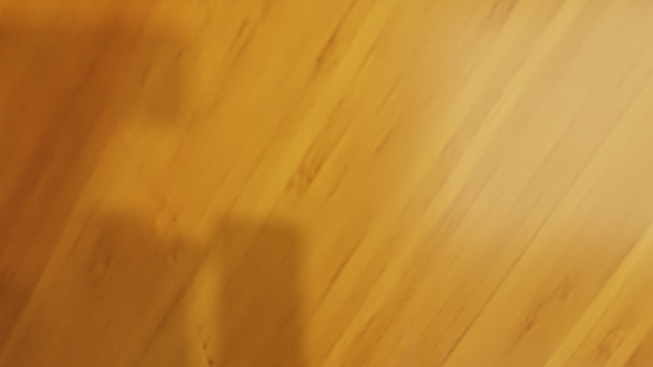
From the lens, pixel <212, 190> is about 135 mm away.
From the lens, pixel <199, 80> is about 129 mm away.
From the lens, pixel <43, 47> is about 127 mm away.
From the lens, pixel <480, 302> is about 144 mm away.
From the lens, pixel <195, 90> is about 130 mm away.
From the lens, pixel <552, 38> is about 130 mm away.
